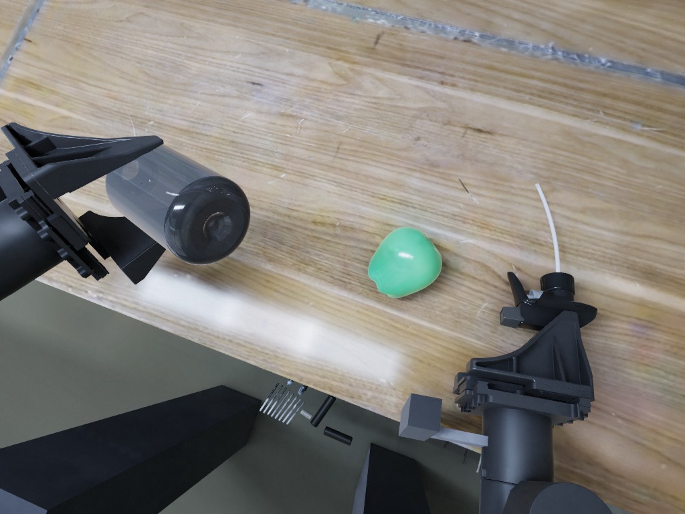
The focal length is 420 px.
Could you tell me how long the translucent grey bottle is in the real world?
The estimated length of the translucent grey bottle is 9.3 cm.
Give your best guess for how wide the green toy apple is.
From the image, the width of the green toy apple is estimated at 7.4 cm.
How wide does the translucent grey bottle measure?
In reality, the translucent grey bottle is 6.2 cm wide.
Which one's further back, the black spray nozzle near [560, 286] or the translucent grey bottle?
Between the black spray nozzle near [560, 286] and the translucent grey bottle, the object deeper in the scene is the black spray nozzle.
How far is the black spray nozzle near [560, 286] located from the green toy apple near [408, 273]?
The distance of the black spray nozzle near [560, 286] from the green toy apple near [408, 273] is about 15.2 cm.
